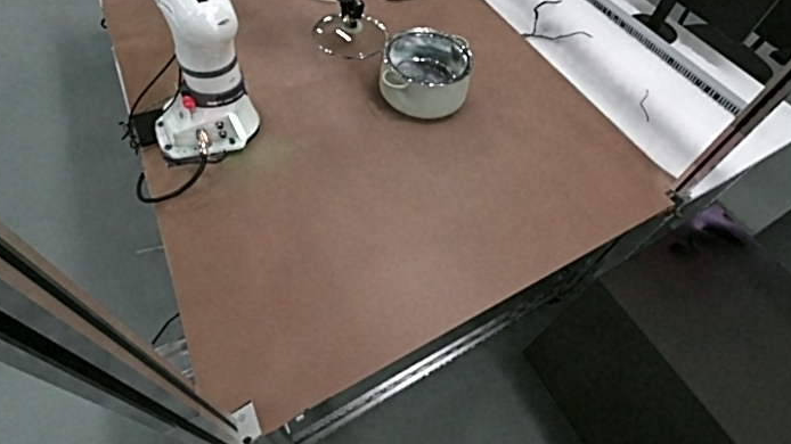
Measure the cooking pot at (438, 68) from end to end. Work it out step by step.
Real size ≈ 23.8 cm
Edge pixels: (380, 63), (468, 82)
Size in pixels = sqrt((468 - 380)^2 + (82 - 63)^2) = 90 px
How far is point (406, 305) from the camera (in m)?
0.87
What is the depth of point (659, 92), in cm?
146.9
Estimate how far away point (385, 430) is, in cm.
137.4
